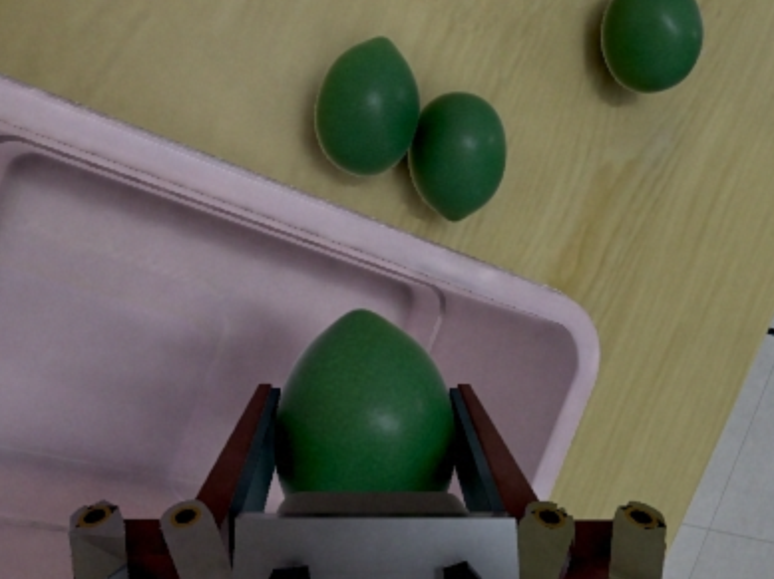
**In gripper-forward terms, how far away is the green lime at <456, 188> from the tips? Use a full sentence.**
For the fingertips to be even with the green lime at <456, 188>, the arm must advance 4.9 inches.

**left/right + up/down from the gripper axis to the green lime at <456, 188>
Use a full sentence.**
To point right at the green lime at <456, 188>, I need to shift 2.0 inches right and 2.4 inches up.

